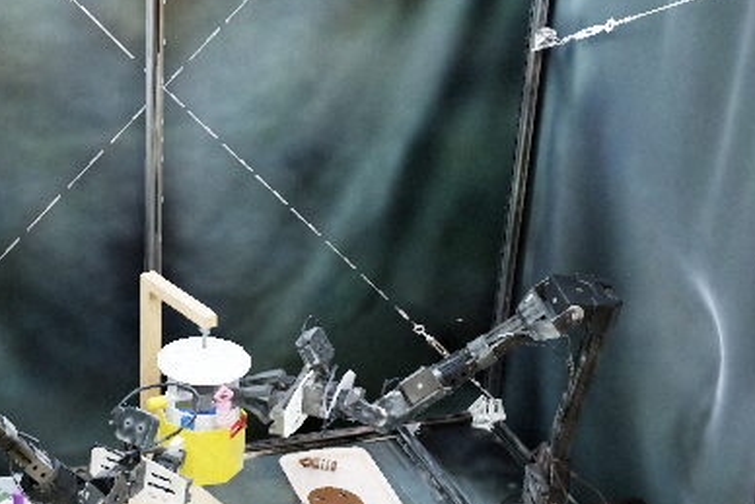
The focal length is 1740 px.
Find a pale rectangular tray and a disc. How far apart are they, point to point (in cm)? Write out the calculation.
Pale rectangular tray: at (353, 462), depth ≈ 284.9 cm
Disc: at (329, 503), depth ≈ 271.9 cm
Difference in the image plane ≈ 7.7 cm
Depth difference = 284.9 - 271.9 = 13.0 cm
Distance = √(difference in the image plane² + depth difference²) = √(7.7² + 13.0²) = 15.1 cm
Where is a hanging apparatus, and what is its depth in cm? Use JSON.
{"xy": [205, 372], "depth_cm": 244.4}
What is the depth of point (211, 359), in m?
2.46
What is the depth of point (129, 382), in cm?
273.7
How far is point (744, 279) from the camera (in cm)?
222.6
